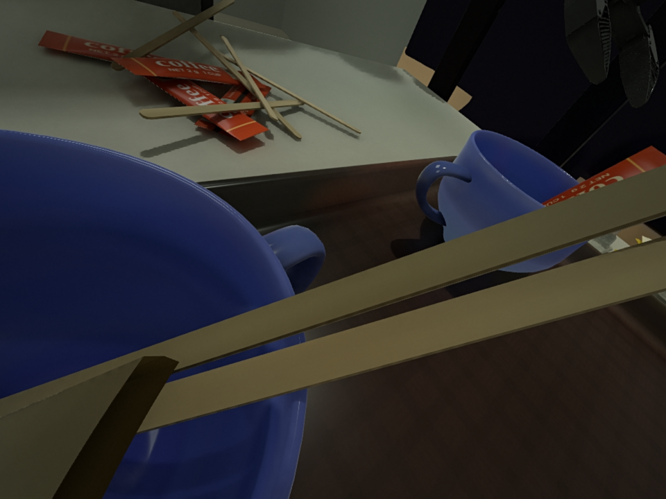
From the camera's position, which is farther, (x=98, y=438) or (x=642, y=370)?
(x=642, y=370)

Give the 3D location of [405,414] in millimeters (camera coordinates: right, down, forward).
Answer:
(29, 62, 102)

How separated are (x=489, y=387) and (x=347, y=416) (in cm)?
6.9

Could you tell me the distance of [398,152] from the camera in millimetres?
255

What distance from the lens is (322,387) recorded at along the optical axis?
0.330ft

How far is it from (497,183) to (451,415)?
0.103 meters

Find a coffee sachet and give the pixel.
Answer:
(164, 64)

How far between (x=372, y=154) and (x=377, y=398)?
0.193 m

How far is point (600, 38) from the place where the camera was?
0.232m

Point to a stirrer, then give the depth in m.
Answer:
(435, 331), 0.034 m

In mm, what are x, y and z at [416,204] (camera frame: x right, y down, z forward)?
(65, -34, 200)

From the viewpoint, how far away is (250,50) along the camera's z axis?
0.302 m

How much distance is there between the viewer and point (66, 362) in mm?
82

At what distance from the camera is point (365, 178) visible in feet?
0.575

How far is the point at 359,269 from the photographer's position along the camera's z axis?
5.60 inches

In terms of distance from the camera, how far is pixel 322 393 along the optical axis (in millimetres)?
99

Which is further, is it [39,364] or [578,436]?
[578,436]

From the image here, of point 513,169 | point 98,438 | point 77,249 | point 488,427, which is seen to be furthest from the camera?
point 513,169

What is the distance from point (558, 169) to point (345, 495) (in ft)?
0.674
